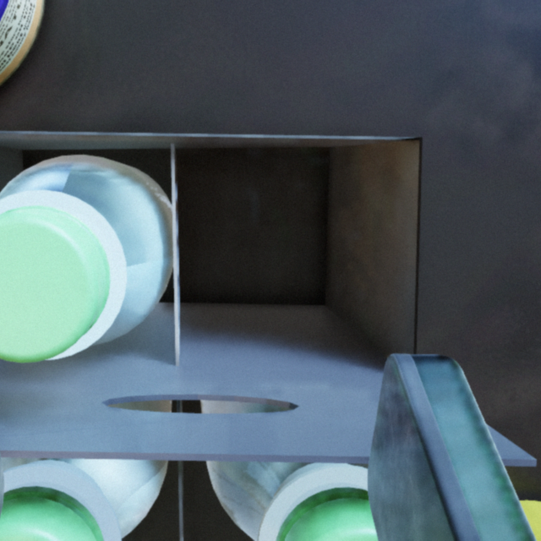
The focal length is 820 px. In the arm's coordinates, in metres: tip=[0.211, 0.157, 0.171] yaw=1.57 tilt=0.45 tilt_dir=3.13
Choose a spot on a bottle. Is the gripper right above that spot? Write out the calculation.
Bottle: at (54, 221)
Going straight down, the gripper lands at: (182, 256)
Gap right in the image ≈ -0.021 m
Gap up in the image ≈ 0.020 m
Image right, in the arm's axes = (cos(yaw), sin(yaw)) = (cos(1.57), sin(1.57)) = (0.001, 1.000)
Image up, in the arm's axes = (-sin(yaw), cos(yaw)) = (-1.000, 0.001)
Move = gap right × image right + gap up × image up = -0.021 × (0.001, 1.000) + 0.020 × (-1.000, 0.001) = (-0.020, -0.021) m
New position = tip + move = (0.211, 0.157) + (-0.020, -0.021) = (0.191, 0.136) m
Distance to move = √((-0.020)² + (-0.021)²) = 0.029 m
Lined up (within 0.02 m)? 0.029 ≥ 0.02, so no
